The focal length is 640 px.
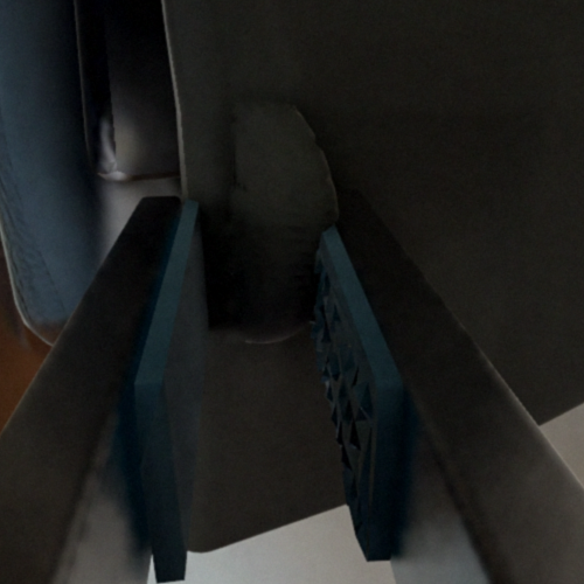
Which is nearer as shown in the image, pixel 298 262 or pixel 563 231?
pixel 298 262

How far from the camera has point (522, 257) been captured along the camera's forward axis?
13.1 cm

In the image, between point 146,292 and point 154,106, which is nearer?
point 146,292

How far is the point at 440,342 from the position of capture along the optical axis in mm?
51

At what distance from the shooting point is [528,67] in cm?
11.3

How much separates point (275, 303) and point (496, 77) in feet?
0.192

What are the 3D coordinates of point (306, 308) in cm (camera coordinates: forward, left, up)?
(8.5, -0.2, -0.2)

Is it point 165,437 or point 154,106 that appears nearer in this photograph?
point 165,437

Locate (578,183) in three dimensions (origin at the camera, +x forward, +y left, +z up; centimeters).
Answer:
(13.7, -6.0, 2.3)

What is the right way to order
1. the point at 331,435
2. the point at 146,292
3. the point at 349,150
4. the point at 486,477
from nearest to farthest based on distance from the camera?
1. the point at 486,477
2. the point at 146,292
3. the point at 349,150
4. the point at 331,435

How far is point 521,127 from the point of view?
0.116m

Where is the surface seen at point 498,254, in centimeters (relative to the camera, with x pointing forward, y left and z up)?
(12.6, -4.0, 0.7)

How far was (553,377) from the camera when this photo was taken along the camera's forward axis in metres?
0.160

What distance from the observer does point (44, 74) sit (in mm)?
128

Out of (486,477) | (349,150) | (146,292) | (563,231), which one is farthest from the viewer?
(563,231)

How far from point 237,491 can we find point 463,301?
5.6 cm

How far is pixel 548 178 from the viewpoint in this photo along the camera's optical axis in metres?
0.128

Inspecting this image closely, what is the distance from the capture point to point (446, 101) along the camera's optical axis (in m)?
0.104

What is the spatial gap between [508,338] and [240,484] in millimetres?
67

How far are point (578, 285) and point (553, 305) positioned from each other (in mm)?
11

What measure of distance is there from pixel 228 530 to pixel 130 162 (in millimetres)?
77

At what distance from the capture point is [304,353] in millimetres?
106
